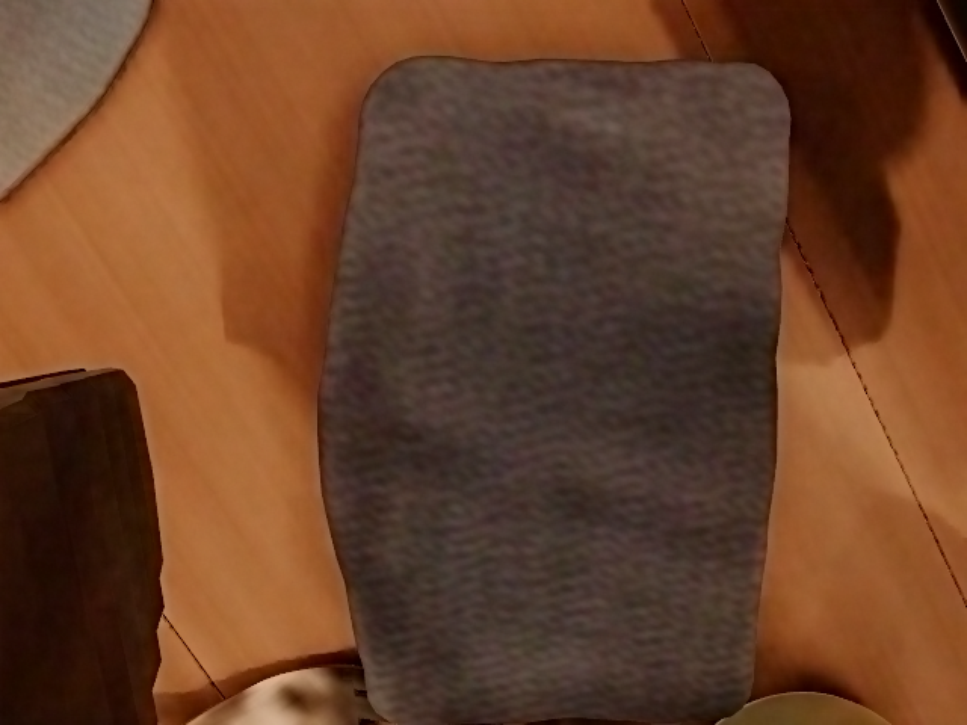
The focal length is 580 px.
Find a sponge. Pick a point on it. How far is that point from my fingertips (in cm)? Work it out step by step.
Where the fingertips would meet: at (584, 486), depth ≈ 8.5 cm
Sponge: at (484, 397), depth ≈ 9.4 cm
Forward = object depth − fingertip depth = 9.4 − 8.5 = 0.9 cm
Right of the fingertips ≈ -1.5 cm
Down from the fingertips ≈ -1.2 cm
Total distance = √(forward² + right² + down²) = √(0.9² + (-1.5)² + (-1.2)²) = 2.1 cm
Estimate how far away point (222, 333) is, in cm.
12.0
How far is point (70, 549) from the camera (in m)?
0.039
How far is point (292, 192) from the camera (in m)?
0.116
